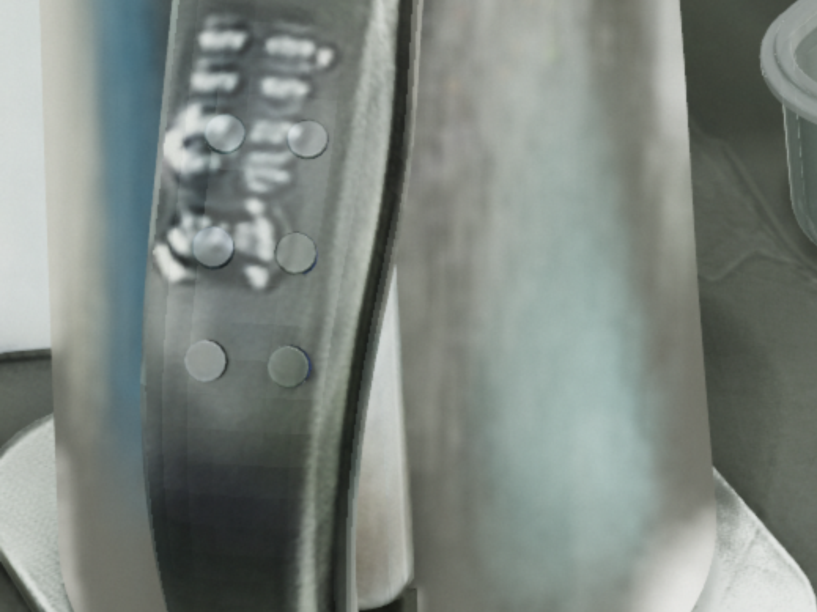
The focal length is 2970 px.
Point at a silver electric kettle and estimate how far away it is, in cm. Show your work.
Location: (439, 567)
Edge pixels: (52, 368), (701, 346)
Apparent size = √((701 - 52)² + (368 - 346)²) = 649 px
True size ≈ 13.8 cm
Depth = focal length × true size / apparent size = 2970 × 13.8 / 649 = 63.2 cm
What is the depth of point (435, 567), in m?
0.616
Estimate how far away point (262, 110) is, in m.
0.500
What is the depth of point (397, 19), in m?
0.510
